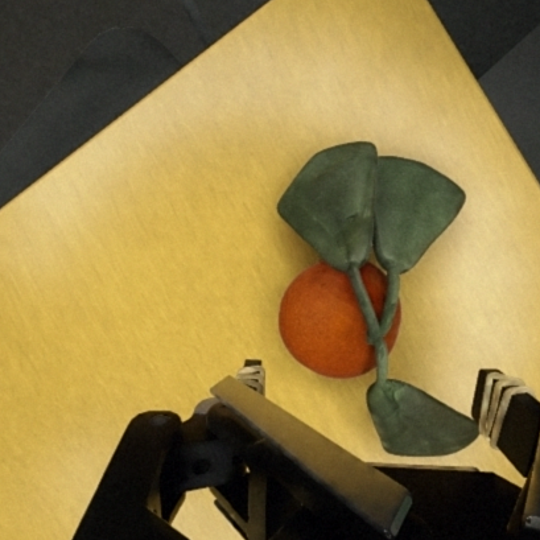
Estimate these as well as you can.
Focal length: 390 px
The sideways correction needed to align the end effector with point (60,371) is 20.6cm left.
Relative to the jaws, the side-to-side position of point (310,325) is 1.8cm left.
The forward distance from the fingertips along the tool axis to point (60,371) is 10.9cm.
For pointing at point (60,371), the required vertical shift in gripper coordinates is down.
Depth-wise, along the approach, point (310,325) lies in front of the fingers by 5.2cm.
